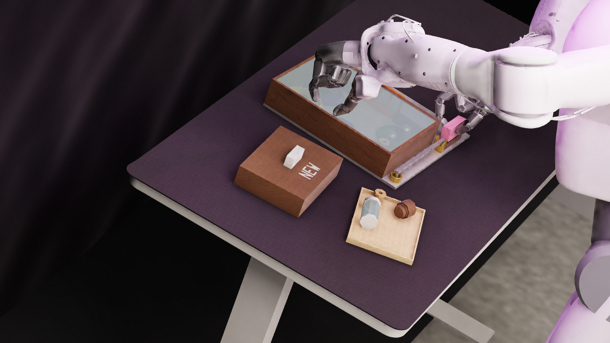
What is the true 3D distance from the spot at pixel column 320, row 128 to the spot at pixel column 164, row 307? Best guess: 83 cm.
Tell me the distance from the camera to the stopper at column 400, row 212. Around 370 cm.
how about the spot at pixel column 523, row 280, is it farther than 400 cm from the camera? yes
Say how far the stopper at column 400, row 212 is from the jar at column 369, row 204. Roughly 7 cm in a straight line.
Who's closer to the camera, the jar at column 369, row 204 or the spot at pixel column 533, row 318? Closer: the jar at column 369, row 204
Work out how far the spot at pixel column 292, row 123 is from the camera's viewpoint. About 387 cm.
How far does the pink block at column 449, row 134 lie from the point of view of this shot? I'd estimate 393 cm.
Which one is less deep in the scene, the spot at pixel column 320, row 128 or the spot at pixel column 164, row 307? The spot at pixel column 320, row 128 is closest.
